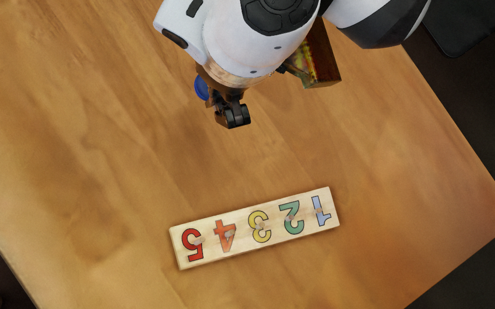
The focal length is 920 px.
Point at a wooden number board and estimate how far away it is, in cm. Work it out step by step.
Position in the image: (208, 232)
Opposite edges: (174, 249), (334, 205)
Span in pixels = √((334 − 174)² + (249 − 205)²) = 166 px
Physical span ≈ 21.7 cm
Depth = focal length × physical span / span in pixels = 920 × 21.7 / 166 = 120.3 cm
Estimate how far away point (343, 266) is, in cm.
120.3
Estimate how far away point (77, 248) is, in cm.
112.8
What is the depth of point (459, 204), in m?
1.256
